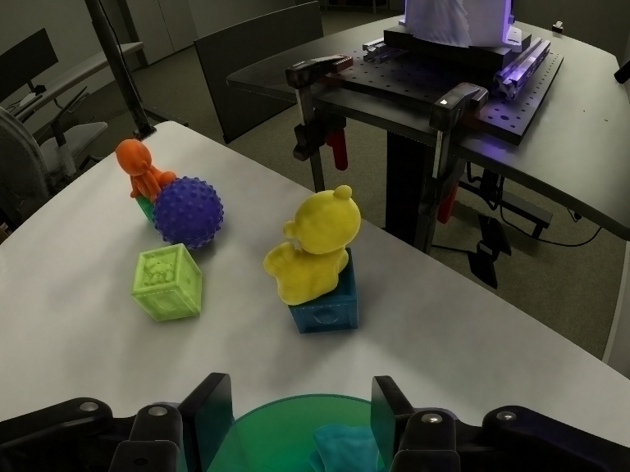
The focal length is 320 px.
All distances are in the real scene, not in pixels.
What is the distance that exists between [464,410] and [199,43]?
1.72 m

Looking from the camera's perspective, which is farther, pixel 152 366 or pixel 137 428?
pixel 152 366

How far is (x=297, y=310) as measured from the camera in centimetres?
25.4

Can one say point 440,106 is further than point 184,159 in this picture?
No

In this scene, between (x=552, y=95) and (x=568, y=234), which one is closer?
(x=552, y=95)

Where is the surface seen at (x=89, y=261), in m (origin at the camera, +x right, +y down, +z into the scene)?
(-0.328, 0.038, 0.391)

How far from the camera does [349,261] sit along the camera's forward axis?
0.877 ft

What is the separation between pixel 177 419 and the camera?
6.3 centimetres

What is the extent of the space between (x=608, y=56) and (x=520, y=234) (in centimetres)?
73.8

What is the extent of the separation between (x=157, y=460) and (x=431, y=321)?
0.27 metres

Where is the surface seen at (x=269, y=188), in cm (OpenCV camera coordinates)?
(-6.2, -6.5, 43.4)

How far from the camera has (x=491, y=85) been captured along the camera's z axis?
336mm

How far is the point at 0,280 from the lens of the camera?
39.6 cm

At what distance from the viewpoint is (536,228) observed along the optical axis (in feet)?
3.33

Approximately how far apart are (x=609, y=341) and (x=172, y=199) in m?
1.26

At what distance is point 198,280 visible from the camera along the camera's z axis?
0.34 metres

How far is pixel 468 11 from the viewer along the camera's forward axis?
28.7cm

